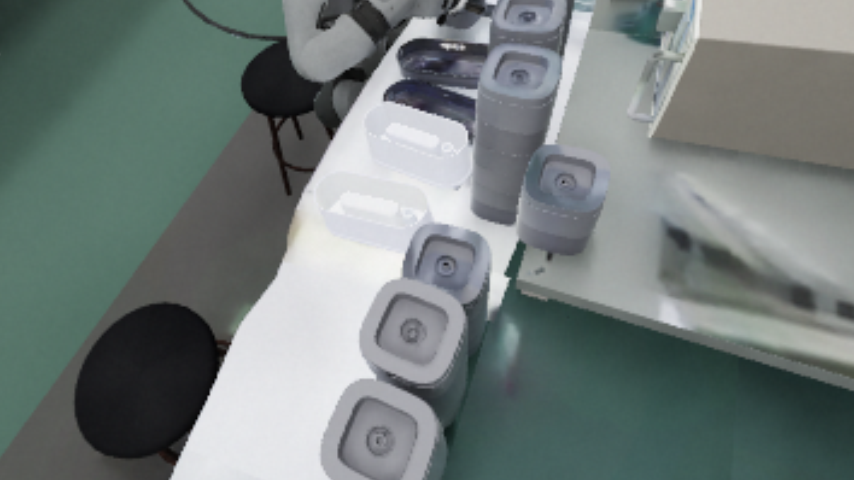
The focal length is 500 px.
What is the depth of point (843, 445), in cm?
51.1
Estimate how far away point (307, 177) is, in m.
1.774
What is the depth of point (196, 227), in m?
1.745
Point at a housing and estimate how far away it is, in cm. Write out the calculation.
Location: (392, 473)
Edge pixels: (330, 419), (433, 470)
Size in pixels = √((433 − 330)² + (470 − 419)²) = 115 px
Real size ≈ 8.2 cm
Distance = focal length × real size / size in pixels = 500 × 8.2 / 115 = 35.7 cm
